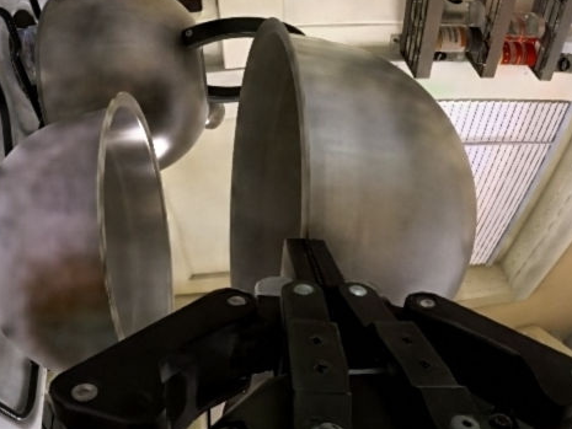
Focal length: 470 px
est. distance point column 385, row 218 to point column 332, row 60 (millimetres)	74
point column 475, row 112 → point column 481, row 155 length (millimetres)	132
range point column 561, row 239 to point column 6, row 69 (millimetres)	1503
